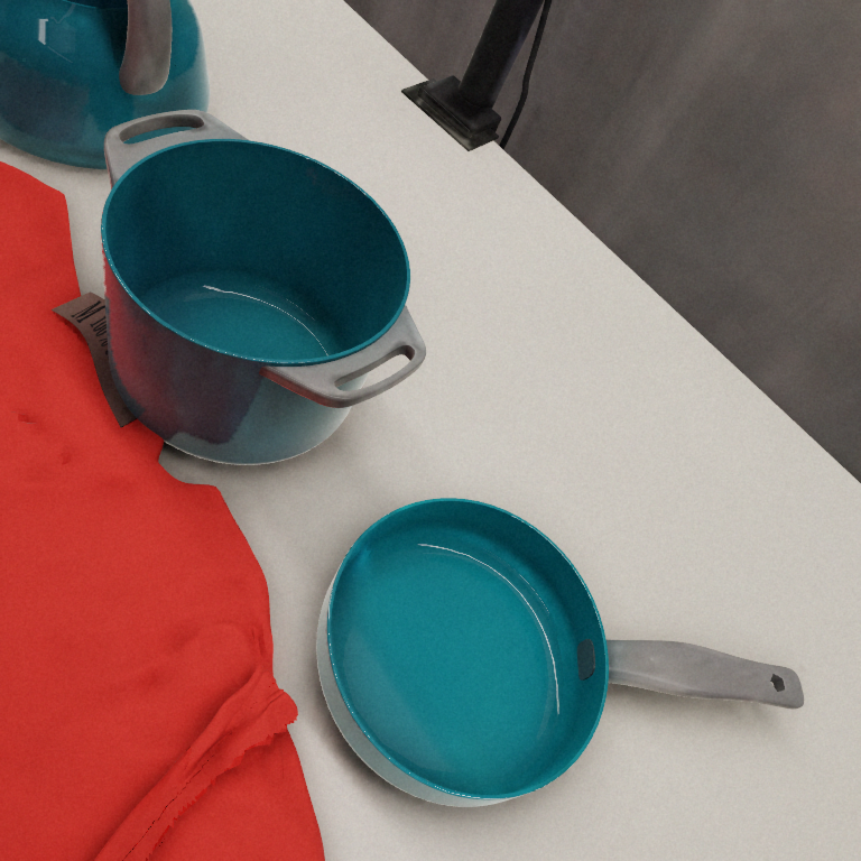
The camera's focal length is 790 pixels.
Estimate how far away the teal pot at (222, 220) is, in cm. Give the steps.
Actual span ≈ 13.2 cm
Opposite edges: (254, 141), (273, 462)
Apparent span = sqrt((273 - 254)^2 + (462 - 141)^2) = 322 px
Distance = focal length * actual span / apparent span = 790 * 13.2 / 322 = 32.4 cm
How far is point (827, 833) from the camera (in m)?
0.33
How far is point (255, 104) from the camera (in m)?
0.47
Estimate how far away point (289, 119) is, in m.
0.47
